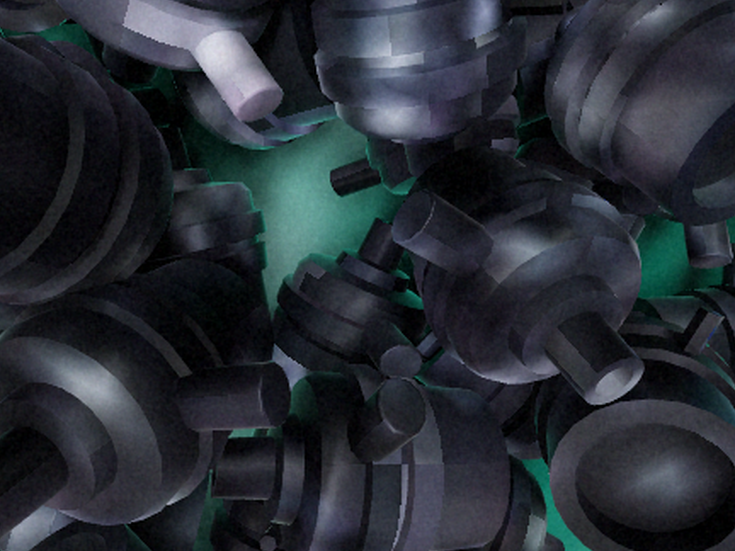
Query: Determine whether the spot at (344, 167) is positioned at a distance of less than 5 cm from the camera.
(A) No
(B) Yes
Result: (A) No
Query: How far back from the lens is the spot at (448, 62)?
(A) 11 cm
(B) 4 cm
(C) 3 cm
(D) 7 cm
Result: (D) 7 cm
Query: Looking at this photo, what's the depth of the spot at (698, 325)?
(A) 8 cm
(B) 16 cm
(C) 4 cm
(D) 33 cm
Result: (A) 8 cm
Query: Say how far the spot at (490, 393) is from the spot at (376, 160).
(A) 3 cm
(B) 5 cm
(C) 9 cm
(D) 2 cm
Result: (B) 5 cm
Query: Is the spot at (376, 160) less than 5 cm from the camera?
(A) Yes
(B) No
Result: (B) No
Query: Find which of the spot at (490, 393) and the spot at (506, 473) lies farther from the camera.
(A) the spot at (490, 393)
(B) the spot at (506, 473)
Result: (A) the spot at (490, 393)
Query: What's the camera depth reading for the spot at (206, 536)?
(A) 20 cm
(B) 13 cm
Result: (B) 13 cm
